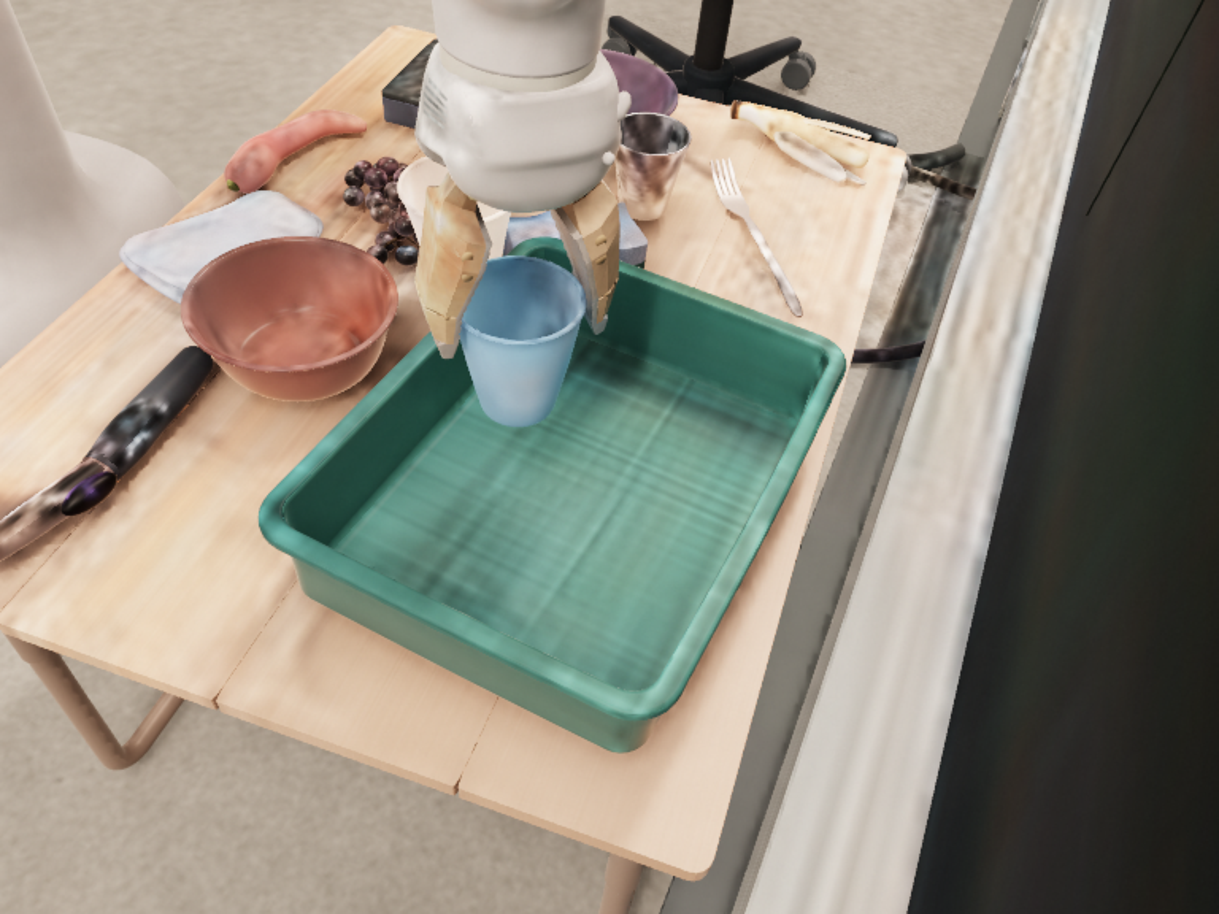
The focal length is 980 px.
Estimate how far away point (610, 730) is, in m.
0.532
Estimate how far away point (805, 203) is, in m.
0.943
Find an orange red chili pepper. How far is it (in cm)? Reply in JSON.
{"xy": [251, 161], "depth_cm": 86.4}
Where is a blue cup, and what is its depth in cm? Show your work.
Location: (500, 351)
Edges: (490, 417), (542, 259)
Size in pixels = sqrt((542 - 490)**2 + (417 - 259)**2) = 166 px
True size ~ 10.0 cm
Distance = focal length * true size / size in pixels = 980 * 10.0 / 166 = 59.0 cm
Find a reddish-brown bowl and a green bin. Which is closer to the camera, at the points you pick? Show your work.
Reddish-brown bowl: at (254, 295), depth ~ 75.5 cm
Green bin: at (553, 611), depth ~ 61.4 cm
Depths: 61.4 < 75.5
Closer to the camera: green bin
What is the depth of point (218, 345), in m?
0.720
